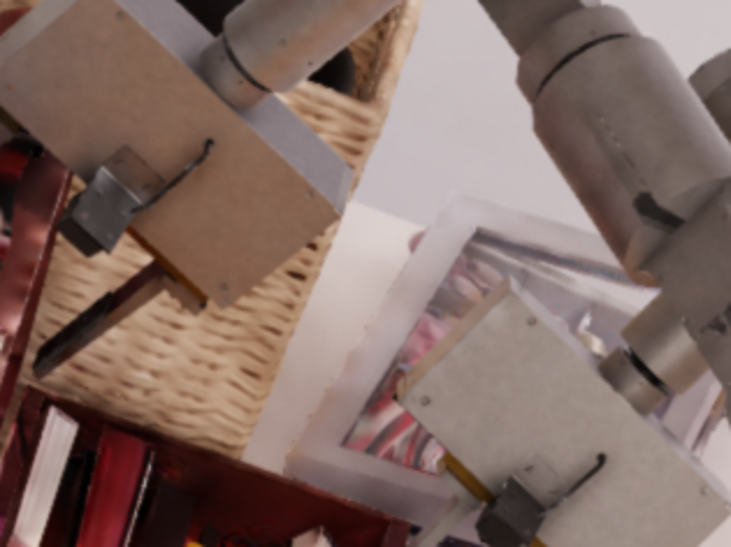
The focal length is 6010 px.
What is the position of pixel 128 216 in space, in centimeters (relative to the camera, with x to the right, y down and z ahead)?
(-11.3, -2.7, 285.7)

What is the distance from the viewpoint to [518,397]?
3083 mm

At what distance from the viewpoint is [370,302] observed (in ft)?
11.461

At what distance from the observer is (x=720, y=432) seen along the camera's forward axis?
3.507 meters

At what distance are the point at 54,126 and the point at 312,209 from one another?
0.128m

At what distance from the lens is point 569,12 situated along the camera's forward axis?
2765 mm

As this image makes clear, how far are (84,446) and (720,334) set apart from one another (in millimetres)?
621

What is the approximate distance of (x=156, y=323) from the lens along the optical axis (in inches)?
124.96

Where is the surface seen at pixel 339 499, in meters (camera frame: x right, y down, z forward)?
(-0.014, 0.121, 3.206)

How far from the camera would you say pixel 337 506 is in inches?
126.19

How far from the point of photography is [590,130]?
2709 millimetres

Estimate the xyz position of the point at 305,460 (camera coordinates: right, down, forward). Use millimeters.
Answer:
(-33, 101, 3238)

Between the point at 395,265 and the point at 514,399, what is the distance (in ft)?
1.515

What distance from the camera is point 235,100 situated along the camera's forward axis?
9.306ft

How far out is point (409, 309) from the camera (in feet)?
11.114
